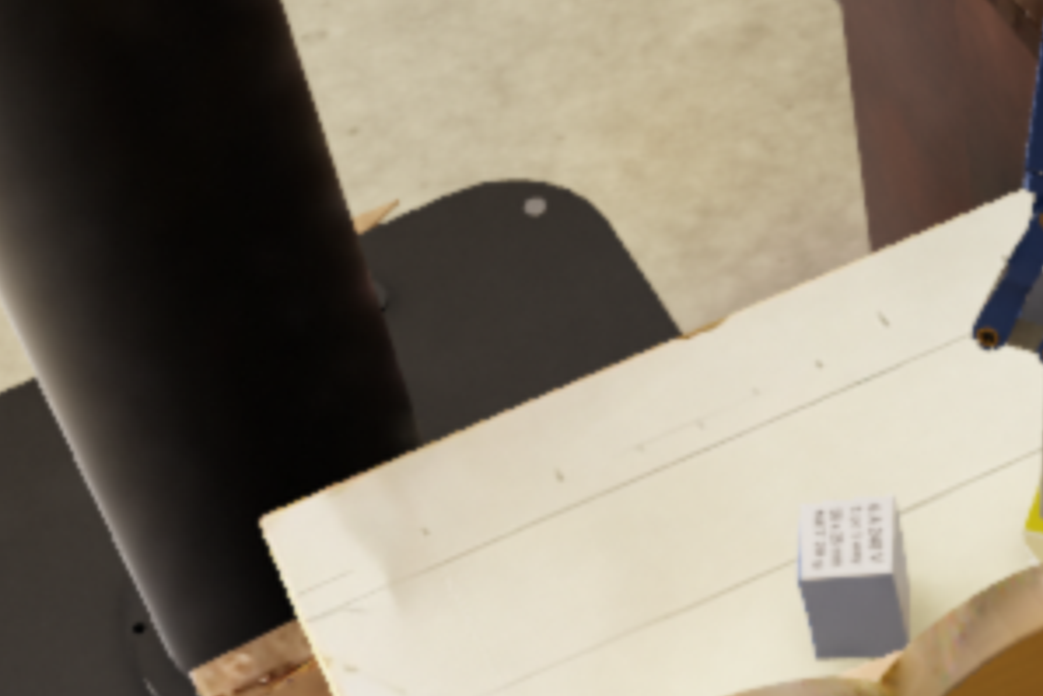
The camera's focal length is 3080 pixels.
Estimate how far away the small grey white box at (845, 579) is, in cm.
90.4
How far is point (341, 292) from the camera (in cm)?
136.3
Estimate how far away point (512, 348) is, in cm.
168.0
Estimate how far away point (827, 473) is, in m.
0.96
